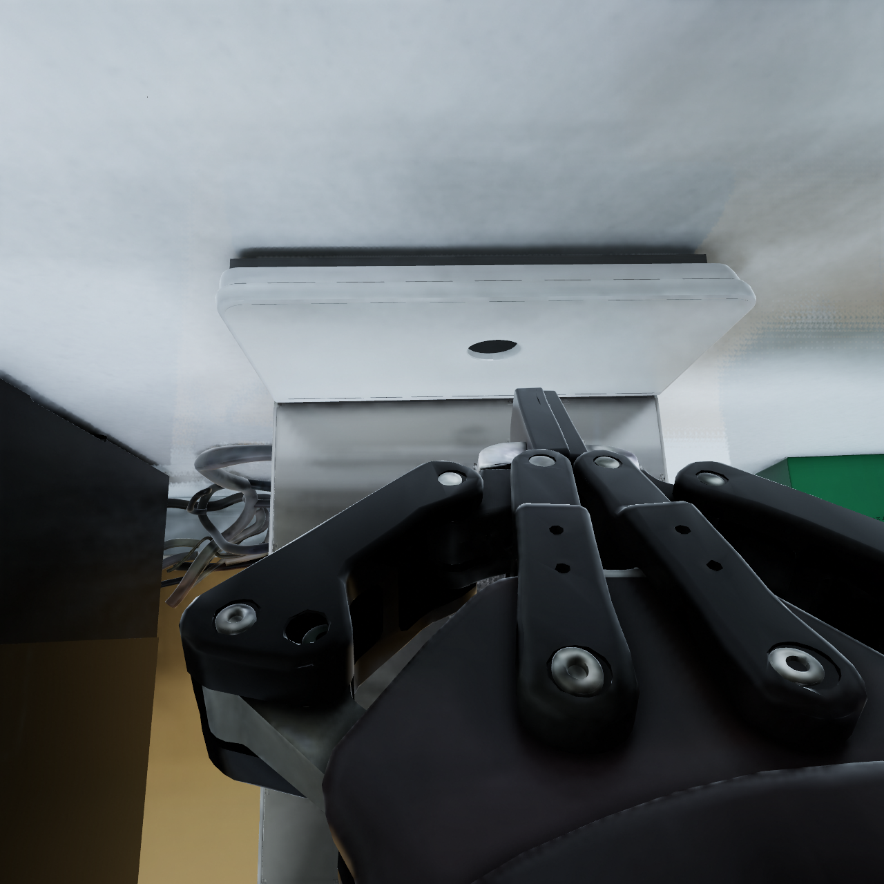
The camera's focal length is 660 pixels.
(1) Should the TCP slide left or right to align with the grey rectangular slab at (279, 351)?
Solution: Hmm, left.
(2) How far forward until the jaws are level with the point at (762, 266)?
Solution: Still 8.8 centimetres.
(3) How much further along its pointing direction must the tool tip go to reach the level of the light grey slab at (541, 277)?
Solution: Looks like 5.8 centimetres.
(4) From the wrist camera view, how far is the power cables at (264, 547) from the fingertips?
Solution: Looks like 37.1 centimetres.
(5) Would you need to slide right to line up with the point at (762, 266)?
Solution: yes
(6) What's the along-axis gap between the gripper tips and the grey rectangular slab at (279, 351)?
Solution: 7.9 centimetres or so.
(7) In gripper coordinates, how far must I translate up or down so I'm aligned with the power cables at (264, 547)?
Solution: Move the gripper 22.0 centimetres down.
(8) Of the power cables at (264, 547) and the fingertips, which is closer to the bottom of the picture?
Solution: The power cables at (264, 547) is nearer the bottom of the picture than the fingertips.
